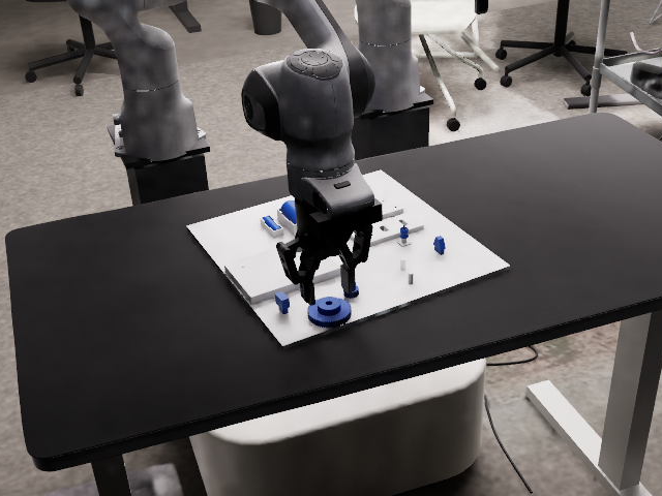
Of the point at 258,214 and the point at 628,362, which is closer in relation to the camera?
the point at 258,214

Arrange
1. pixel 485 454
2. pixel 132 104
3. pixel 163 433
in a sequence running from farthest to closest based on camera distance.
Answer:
pixel 485 454 → pixel 132 104 → pixel 163 433

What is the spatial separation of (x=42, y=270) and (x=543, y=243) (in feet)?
2.627

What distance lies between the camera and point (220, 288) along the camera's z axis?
1345 millimetres

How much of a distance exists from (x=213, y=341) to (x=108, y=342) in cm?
15.0

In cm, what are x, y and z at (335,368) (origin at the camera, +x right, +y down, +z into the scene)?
(0.6, 15.9, 117.4)

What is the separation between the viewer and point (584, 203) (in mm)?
1519

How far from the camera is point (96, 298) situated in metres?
1.338

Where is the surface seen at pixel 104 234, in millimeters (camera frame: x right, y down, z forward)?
(-385, -24, 1502)

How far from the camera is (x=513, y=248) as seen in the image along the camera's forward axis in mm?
1406

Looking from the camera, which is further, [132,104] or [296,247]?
[132,104]

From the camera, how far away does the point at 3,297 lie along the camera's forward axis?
273.5 cm

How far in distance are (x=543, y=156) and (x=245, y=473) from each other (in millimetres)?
855

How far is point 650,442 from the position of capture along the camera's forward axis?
6.882 feet

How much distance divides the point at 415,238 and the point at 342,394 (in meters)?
0.363

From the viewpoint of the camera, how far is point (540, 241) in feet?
4.662

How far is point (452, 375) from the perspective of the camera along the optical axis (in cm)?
188.5

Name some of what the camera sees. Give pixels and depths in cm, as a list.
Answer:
- large blue disc [333,308]: 124.3 cm
